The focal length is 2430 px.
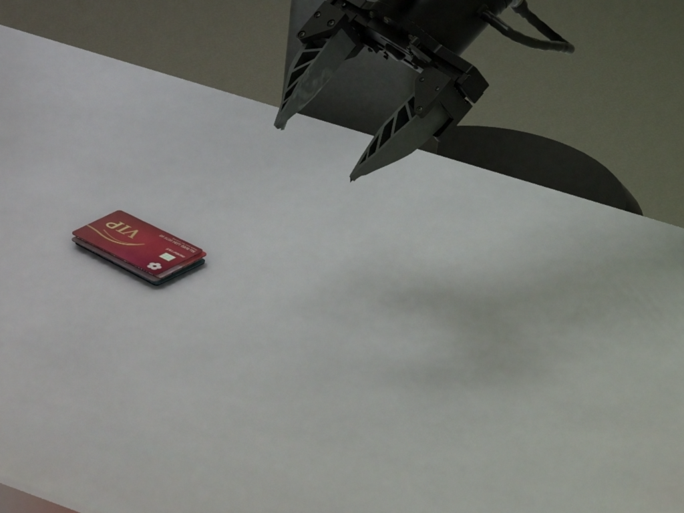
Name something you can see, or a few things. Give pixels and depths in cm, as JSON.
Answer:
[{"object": "red card", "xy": [129, 232], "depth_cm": 181.8}]

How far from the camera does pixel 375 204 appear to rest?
1923 millimetres

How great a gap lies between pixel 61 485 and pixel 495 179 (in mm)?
569

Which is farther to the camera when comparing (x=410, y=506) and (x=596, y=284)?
(x=596, y=284)

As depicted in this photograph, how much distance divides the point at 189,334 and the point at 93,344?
7.0cm

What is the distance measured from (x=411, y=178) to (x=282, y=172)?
0.343ft

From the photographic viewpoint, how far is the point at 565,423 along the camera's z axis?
5.476 feet

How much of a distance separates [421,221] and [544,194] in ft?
0.396

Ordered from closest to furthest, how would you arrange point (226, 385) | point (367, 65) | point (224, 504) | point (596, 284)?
point (224, 504) < point (226, 385) < point (596, 284) < point (367, 65)

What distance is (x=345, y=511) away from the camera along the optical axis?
1553 millimetres

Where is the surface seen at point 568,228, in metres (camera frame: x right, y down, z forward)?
(0.179, -0.022, 1.918)

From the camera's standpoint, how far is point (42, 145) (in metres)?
1.957

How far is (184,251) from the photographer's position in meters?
1.801

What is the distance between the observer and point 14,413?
161.5 centimetres

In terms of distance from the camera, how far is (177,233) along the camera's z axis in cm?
185.0

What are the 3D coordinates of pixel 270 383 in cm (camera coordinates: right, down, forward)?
(-4.9, 8.8, 167.7)

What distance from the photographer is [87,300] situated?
1750 millimetres

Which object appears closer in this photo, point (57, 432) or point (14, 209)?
point (57, 432)
